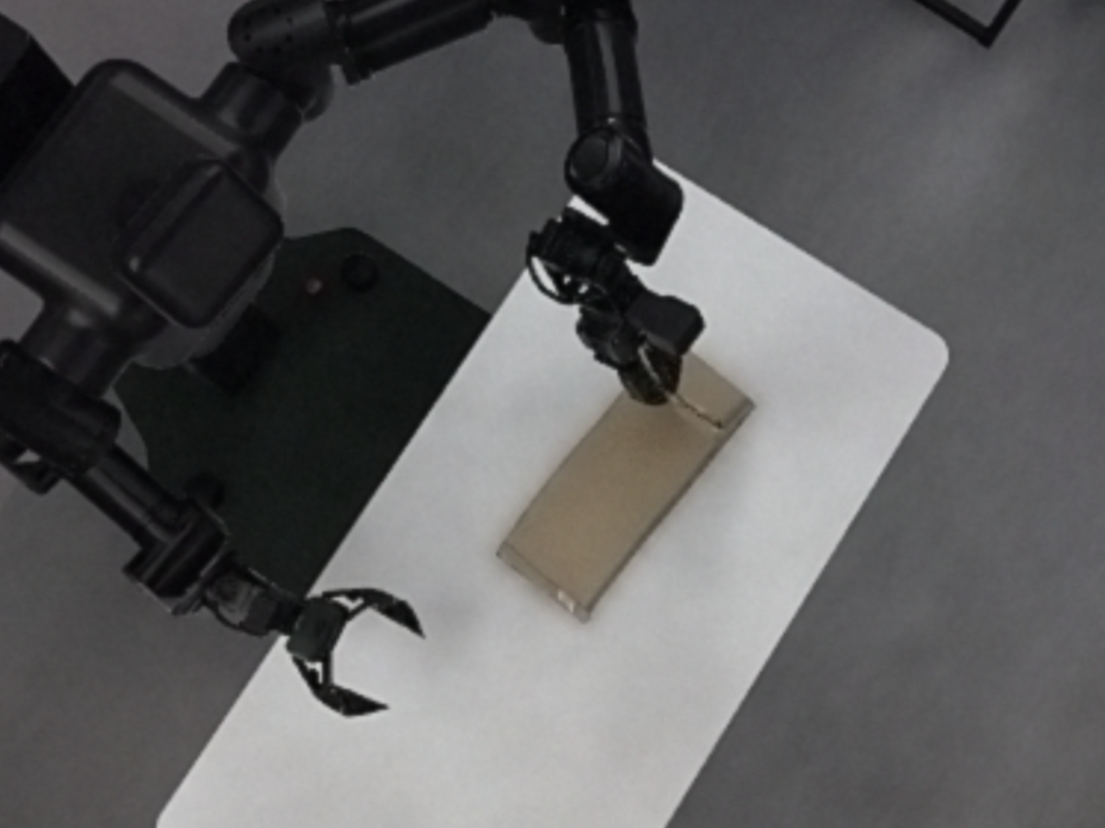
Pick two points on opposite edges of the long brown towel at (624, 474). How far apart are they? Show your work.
True size: about 39.2 cm
Endpoints: (538, 586), (709, 366)
Size in the image = sqrt((709 - 538)^2 + (586 - 366)^2) = 279 px
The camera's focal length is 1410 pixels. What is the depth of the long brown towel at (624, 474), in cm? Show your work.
Depth = focal length * true size / size in the image = 1410 * 39.2 / 279 = 198.1 cm
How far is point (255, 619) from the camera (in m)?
1.64
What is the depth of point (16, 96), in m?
1.40
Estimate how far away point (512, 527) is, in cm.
200.2
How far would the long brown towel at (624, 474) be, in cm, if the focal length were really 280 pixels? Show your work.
Depth = focal length * true size / size in the image = 280 * 39.2 / 279 = 39.3 cm
